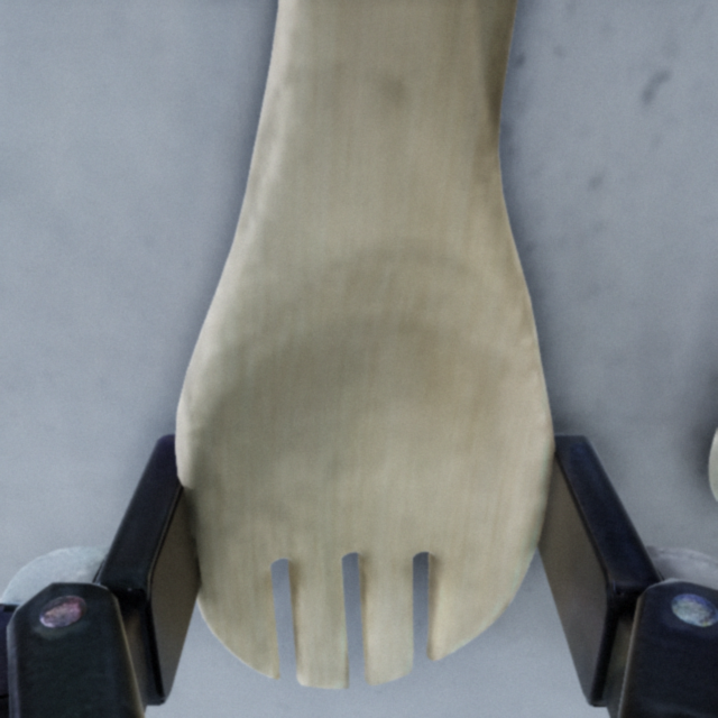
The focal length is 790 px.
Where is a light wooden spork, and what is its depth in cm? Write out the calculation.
Position in the image: (419, 287)
Edge pixels: (196, 344), (538, 344)
Size in the image = 538 - 196 = 342 px
Physical size ≈ 4.7 cm
Depth = focal length · physical size / size in the image = 790 · 4.7 / 342 = 10.9 cm
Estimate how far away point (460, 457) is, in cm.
12.3
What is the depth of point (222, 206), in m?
0.113
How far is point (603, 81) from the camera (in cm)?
10.4
